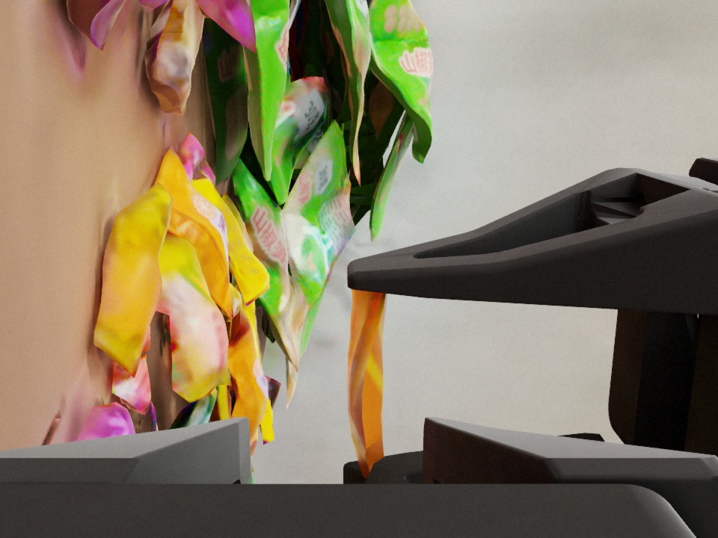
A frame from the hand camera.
[request] Less than 10 centimeters from the camera: is that where the small orange packet at pixel x=369, y=397 is?
a: No
b: Yes
[reply] a
[request] please estimate depth for the spot at pixel x=283, y=222
a: 99.6 centimeters
b: 52.4 centimeters
[reply] b
[request] distance from camera to the large green packet at pixel x=314, y=217?
a: 11.9 centimeters
b: 25.5 centimeters
c: 54.4 centimeters
d: 116.3 centimeters
[reply] c
[request] Which is nearer to the camera, would you say: the spot at pixel x=618, y=108 or the spot at pixel x=535, y=223?
a: the spot at pixel x=535, y=223
b: the spot at pixel x=618, y=108
[reply] a
[request] How far off is the spot at pixel x=671, y=382 from whoever took this picture?
a: 20.0 centimeters
b: 11.7 centimeters
[reply] a
[request] Which has the larger depth value, the spot at pixel x=304, y=431 or the spot at pixel x=599, y=276?
a: the spot at pixel x=599, y=276
b: the spot at pixel x=304, y=431
[reply] b
